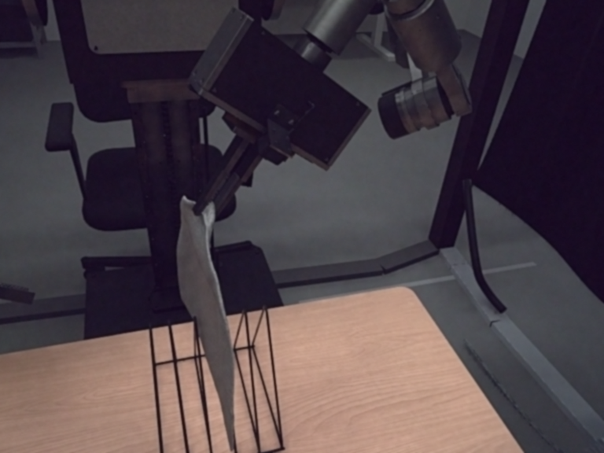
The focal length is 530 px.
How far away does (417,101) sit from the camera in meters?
0.688

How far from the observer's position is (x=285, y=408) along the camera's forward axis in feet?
2.519

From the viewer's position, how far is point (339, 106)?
0.511 m

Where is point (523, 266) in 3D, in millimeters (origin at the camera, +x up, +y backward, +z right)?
(-161, -2131, 897)

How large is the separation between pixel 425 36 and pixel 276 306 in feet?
3.101

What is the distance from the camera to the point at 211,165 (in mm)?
1716

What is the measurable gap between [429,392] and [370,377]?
0.091m

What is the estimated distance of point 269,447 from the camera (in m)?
0.717

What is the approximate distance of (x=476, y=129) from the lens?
6.038 ft

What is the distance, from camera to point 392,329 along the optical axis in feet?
2.985

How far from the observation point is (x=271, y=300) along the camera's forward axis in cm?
141.2

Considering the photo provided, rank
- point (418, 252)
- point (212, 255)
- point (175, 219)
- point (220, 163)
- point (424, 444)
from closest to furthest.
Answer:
1. point (220, 163)
2. point (424, 444)
3. point (175, 219)
4. point (212, 255)
5. point (418, 252)

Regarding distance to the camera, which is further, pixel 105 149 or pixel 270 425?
pixel 105 149

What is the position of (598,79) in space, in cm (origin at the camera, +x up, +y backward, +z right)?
(55.7, -198.6, 111.7)

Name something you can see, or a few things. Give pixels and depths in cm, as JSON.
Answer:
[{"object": "grey cloth", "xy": [202, 278], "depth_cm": 56.8}, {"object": "office chair", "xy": [122, 189], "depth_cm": 156.6}, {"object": "black wire rack", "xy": [160, 432], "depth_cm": 65.9}]

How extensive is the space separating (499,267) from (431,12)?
1.742 meters

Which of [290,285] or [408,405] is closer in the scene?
[408,405]

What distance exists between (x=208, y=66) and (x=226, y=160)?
0.095 meters
